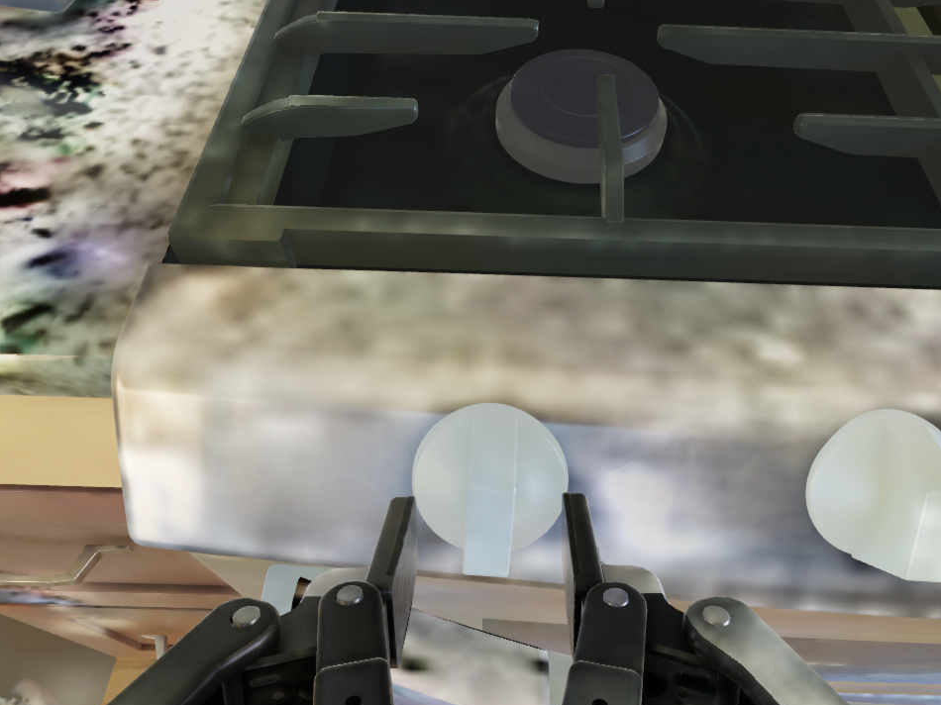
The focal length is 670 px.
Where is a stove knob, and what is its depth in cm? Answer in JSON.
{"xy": [511, 465], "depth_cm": 18.9}
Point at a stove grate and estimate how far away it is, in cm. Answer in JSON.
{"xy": [288, 56], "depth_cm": 29.9}
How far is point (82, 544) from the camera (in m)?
0.491
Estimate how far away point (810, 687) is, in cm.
11.0
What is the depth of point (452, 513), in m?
0.209
